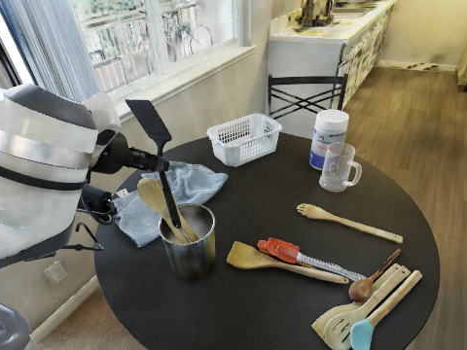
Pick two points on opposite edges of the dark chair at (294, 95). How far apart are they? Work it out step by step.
True size: about 43.3 cm
Opposite edges: (267, 96), (344, 95)
Apparent size = sqrt((344 - 267)^2 + (96 - 95)^2) = 77 px
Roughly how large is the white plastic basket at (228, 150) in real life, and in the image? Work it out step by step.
True size: about 30.3 cm
Opposite edges: (213, 150), (282, 127)
Apparent size = sqrt((282 - 213)^2 + (150 - 127)^2) = 73 px
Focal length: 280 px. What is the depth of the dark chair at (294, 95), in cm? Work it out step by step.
Depth = focal length * true size / apparent size = 280 * 43.3 / 77 = 157.5 cm
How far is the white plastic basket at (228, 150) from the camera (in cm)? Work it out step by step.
Depth = focal length * true size / apparent size = 280 * 30.3 / 73 = 116.2 cm
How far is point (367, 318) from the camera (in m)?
0.613
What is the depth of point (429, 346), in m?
1.224
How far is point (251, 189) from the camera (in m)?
1.024
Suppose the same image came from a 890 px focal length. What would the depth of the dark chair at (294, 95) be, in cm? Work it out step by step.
Depth = focal length * true size / apparent size = 890 * 43.3 / 77 = 500.5 cm
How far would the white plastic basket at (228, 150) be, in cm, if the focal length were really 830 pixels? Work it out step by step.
Depth = focal length * true size / apparent size = 830 * 30.3 / 73 = 344.5 cm
